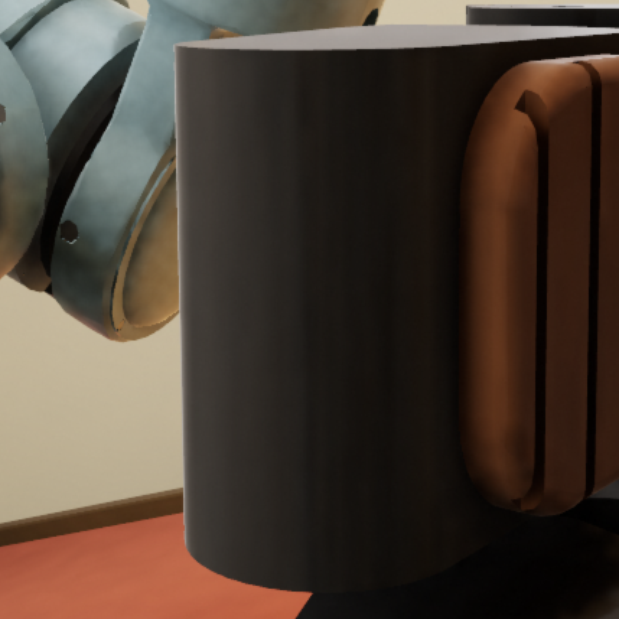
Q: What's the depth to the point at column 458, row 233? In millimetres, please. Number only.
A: 54
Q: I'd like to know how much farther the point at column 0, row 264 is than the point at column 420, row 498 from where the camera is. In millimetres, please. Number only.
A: 364
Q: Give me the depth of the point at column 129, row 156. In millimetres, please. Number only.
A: 417
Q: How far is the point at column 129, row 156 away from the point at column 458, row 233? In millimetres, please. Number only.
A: 370
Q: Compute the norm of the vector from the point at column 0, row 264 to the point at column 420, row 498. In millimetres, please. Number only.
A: 376
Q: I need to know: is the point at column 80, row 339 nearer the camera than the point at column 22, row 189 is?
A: No.
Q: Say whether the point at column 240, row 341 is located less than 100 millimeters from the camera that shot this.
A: Yes.
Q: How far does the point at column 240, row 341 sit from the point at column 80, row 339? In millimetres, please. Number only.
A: 1526
